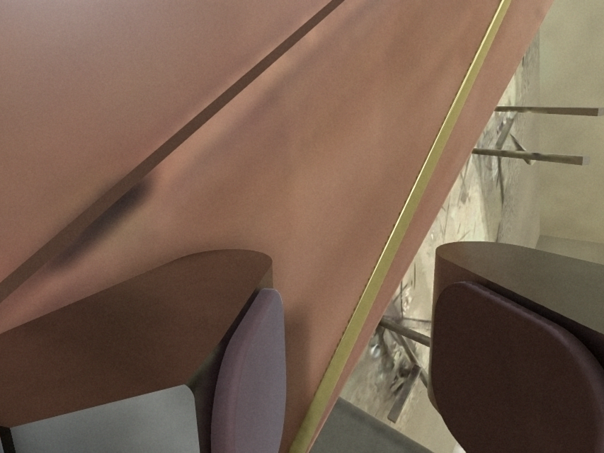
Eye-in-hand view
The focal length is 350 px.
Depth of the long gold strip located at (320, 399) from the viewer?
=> 119 mm
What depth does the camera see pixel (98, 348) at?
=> 38 mm
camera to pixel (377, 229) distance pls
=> 133 mm
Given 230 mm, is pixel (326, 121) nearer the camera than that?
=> Yes
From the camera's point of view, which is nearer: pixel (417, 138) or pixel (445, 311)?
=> Pixel (445, 311)
